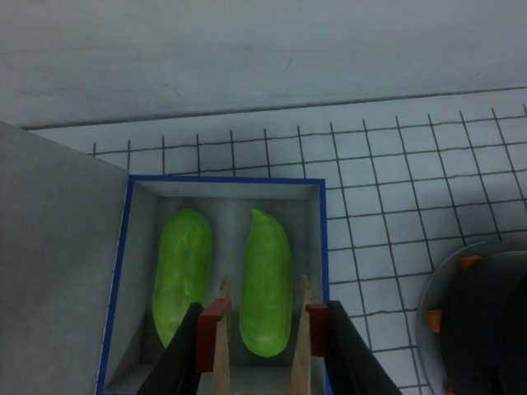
1. Whether the spot at pixel [467, 155] is to the gripper's right.
Yep.
2. Give me the depth of the spot at pixel [189, 100]. Tell me briefly.
The camera is 14.2 inches from the spot at pixel [189, 100].
3. tcp to the spot at pixel [467, 155] along the approach axis, how far
Tell me briefly.
Still 10.4 inches.
4. Straight-line distance, gripper fingertips to the spot at pixel [356, 35]? Tell me briefly.
About 11.5 inches.
5. Which way to the spot at pixel [189, 100] from the tool tip, left or right? Tell me briefly.
I'd say left.
